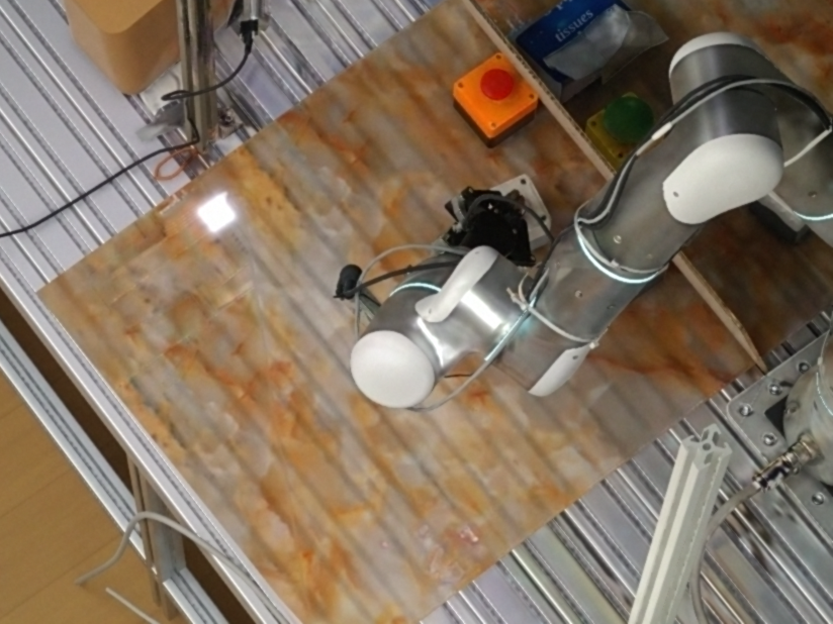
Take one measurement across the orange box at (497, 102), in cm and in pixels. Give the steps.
Actual span ≈ 9.5 cm
Edge pixels: (471, 71), (519, 129)
Apparent span = √((519 - 471)² + (129 - 71)²) = 75 px
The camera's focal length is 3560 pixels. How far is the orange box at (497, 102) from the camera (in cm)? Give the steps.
Depth = focal length · actual span / apparent span = 3560 · 9.5 / 75 = 450.9 cm
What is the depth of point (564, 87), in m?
4.312
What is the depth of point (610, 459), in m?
4.195
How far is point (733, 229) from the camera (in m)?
4.302
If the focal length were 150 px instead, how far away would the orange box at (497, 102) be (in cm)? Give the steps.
Depth = focal length · actual span / apparent span = 150 · 9.5 / 75 = 19.0 cm
